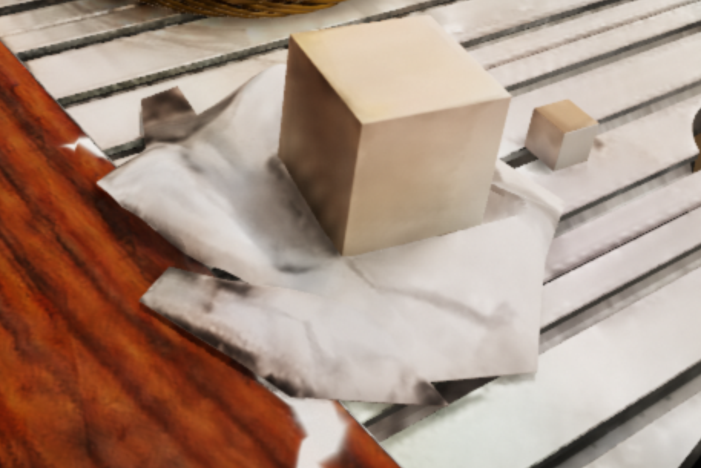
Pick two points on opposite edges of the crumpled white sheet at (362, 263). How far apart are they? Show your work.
Real span ≈ 16.3 cm
Edge pixels: (127, 160), (538, 341)
Span in pixels = √((538 - 127)² + (341 - 160)²) = 449 px
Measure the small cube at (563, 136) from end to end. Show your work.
Real span ≈ 3.2 cm
Edge pixels: (532, 112), (588, 157)
Span in pixels = √((588 - 532)² + (157 - 112)²) = 72 px
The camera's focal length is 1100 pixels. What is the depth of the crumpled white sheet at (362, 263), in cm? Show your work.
Distance from the camera = focal length · real span / span in pixels = 1100 · 16.3 / 449 = 39.9 cm
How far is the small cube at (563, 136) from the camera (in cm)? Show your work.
Distance from the camera = focal length · real span / span in pixels = 1100 · 3.2 / 72 = 48.9 cm
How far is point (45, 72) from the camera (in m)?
0.470
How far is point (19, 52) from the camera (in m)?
0.481
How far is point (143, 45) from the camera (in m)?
0.498
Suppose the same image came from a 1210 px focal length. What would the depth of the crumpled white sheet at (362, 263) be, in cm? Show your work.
Distance from the camera = focal length · real span / span in pixels = 1210 · 16.3 / 449 = 43.9 cm
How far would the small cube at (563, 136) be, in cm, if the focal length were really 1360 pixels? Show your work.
Distance from the camera = focal length · real span / span in pixels = 1360 · 3.2 / 72 = 60.4 cm
